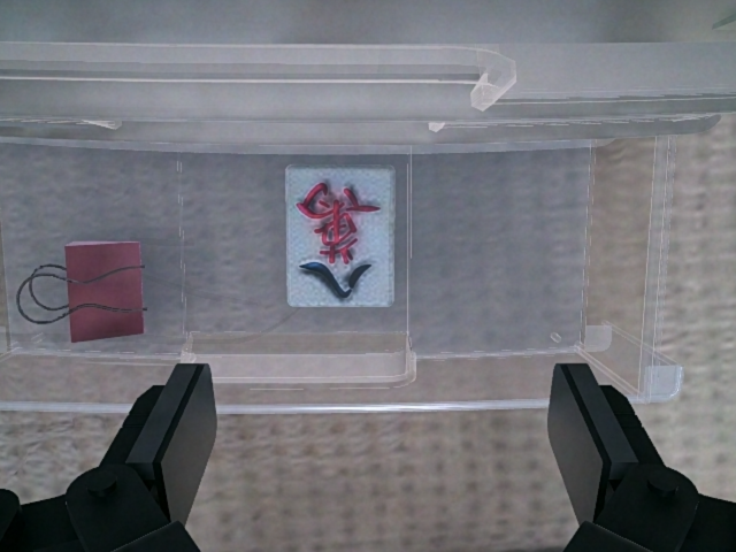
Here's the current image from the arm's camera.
Along the optical axis, the white mahjong tile located at (x=350, y=237) is offset behind the spot at (x=604, y=452) by 7.3 cm.
For the spot at (x=719, y=209) versus the spot at (x=156, y=136), the deeper object is the spot at (x=719, y=209).
The distance between the lens and the spot at (x=442, y=496) is 24.6 cm.
The distance between the camera and the spot at (x=284, y=458) comes out to 24.4 cm.
Relative to the camera, the spot at (x=117, y=253) sits at a depth of 21.3 cm.
The distance between the lens and the spot at (x=635, y=114) is 10.1 cm.
The real-world distance between the white mahjong tile located at (x=350, y=237) and the spot at (x=604, y=452) is approximately 9.9 cm.
